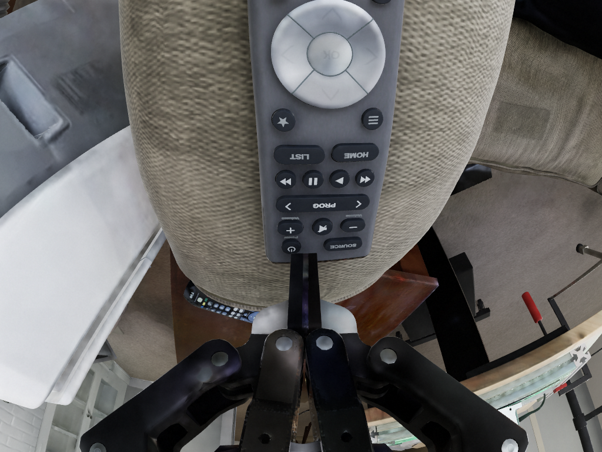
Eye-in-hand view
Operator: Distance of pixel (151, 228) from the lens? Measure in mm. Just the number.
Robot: 262
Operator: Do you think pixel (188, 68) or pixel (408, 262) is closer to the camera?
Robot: pixel (188, 68)
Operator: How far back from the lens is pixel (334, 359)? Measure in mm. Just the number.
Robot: 78
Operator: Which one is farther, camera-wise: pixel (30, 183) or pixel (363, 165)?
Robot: pixel (30, 183)
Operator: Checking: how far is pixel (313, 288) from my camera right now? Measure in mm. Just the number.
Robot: 103
